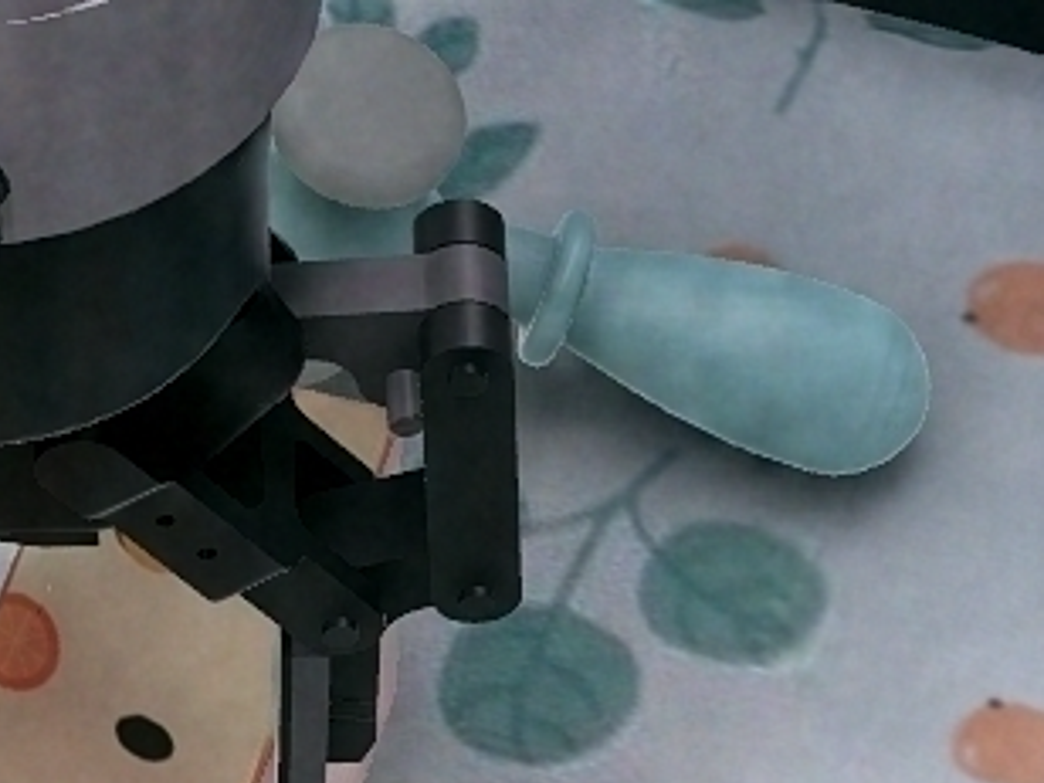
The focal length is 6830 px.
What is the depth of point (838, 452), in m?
1.167
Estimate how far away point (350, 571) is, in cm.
90.4
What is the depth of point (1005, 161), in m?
1.223
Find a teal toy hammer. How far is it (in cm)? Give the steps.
Pixel: (852, 408)
Edge pixels: (682, 419), (735, 261)
Size in pixels = sqrt((735 - 682)^2 + (419 - 261)^2) = 167 px
Real size ≈ 2.8 cm
Distance from the camera = focal length * real size / size in pixels = 6830 * 2.8 / 167 = 114.5 cm
